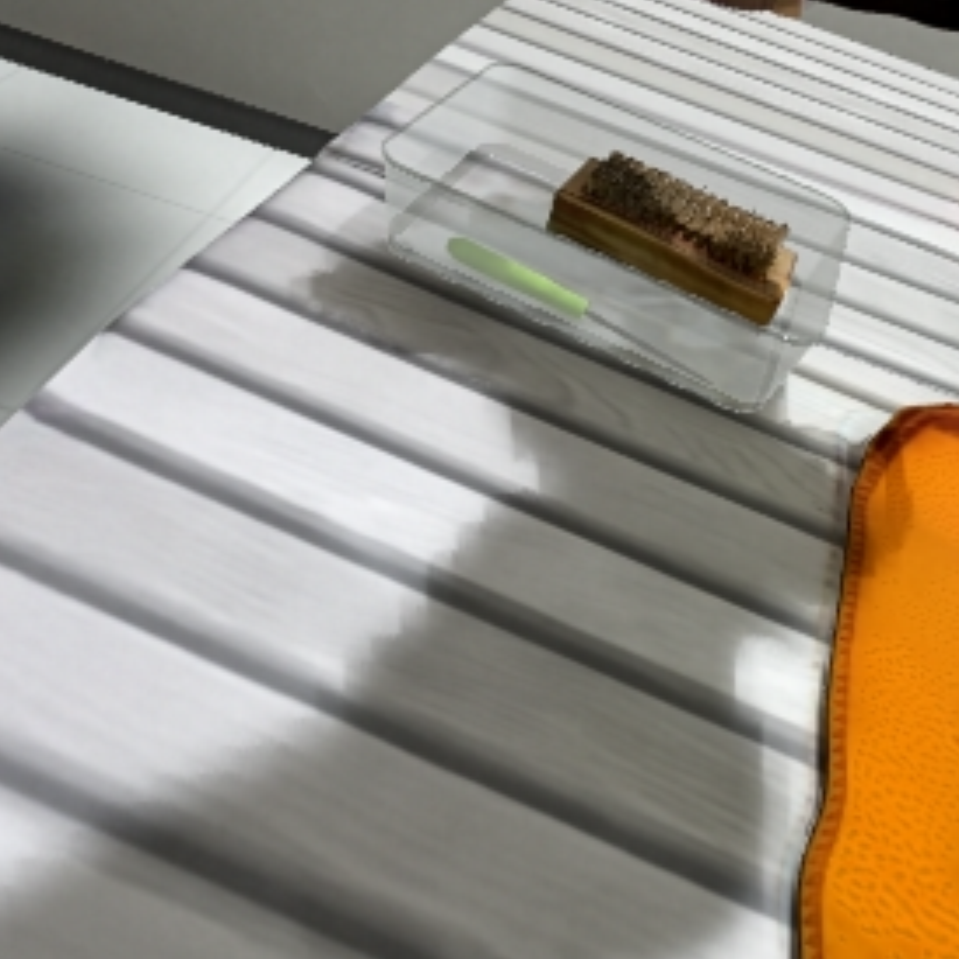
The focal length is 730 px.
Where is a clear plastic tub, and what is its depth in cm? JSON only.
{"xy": [498, 166], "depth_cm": 36.3}
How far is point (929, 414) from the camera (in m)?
0.292
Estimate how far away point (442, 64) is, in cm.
42.5
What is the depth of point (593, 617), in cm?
21.7
